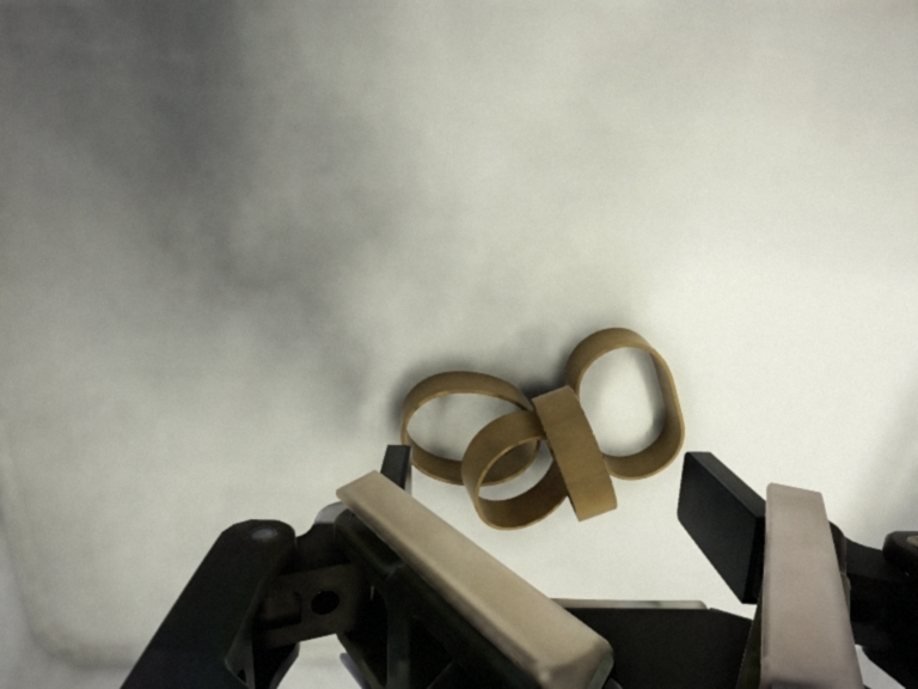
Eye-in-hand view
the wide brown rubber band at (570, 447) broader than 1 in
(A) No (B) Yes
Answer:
(A) No
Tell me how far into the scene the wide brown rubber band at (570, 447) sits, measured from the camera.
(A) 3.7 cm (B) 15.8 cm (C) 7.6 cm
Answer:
(B) 15.8 cm
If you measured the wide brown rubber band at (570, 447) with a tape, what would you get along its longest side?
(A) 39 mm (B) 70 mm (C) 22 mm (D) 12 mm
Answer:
(A) 39 mm
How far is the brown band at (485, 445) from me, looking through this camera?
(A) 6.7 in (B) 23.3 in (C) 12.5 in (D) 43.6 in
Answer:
(A) 6.7 in
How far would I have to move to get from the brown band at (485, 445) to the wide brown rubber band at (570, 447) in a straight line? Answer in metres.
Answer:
0.026 m
